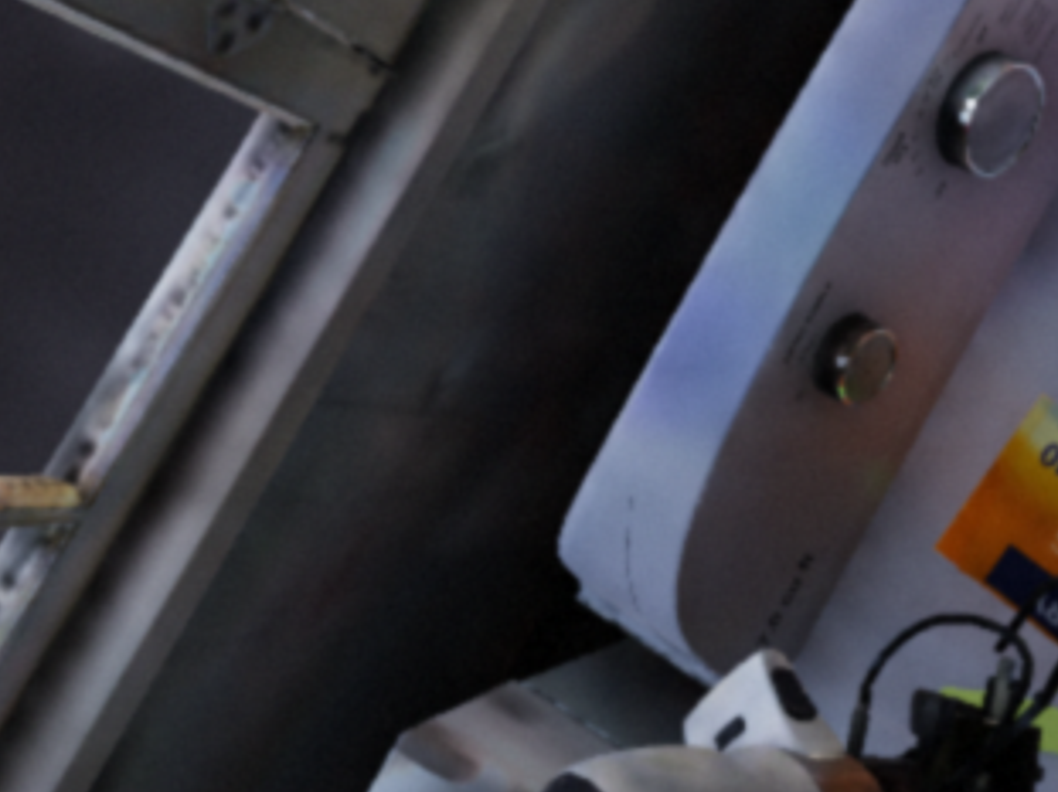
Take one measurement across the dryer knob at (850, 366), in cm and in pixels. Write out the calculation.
Real span ≈ 4.9 cm
Edge pixels: (834, 400), (873, 321)
Span in the image = √((873 - 834)² + (400 - 321)²) = 88 px
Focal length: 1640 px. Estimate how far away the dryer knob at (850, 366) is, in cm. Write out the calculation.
Depth = focal length · real span / span in the image = 1640 · 4.9 / 88 = 91.3 cm
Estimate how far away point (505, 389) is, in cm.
137.8
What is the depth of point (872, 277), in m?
0.92
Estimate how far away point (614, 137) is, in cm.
130.2
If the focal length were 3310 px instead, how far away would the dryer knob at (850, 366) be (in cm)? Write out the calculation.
Depth = focal length · real span / span in the image = 3310 · 4.9 / 88 = 184.3 cm
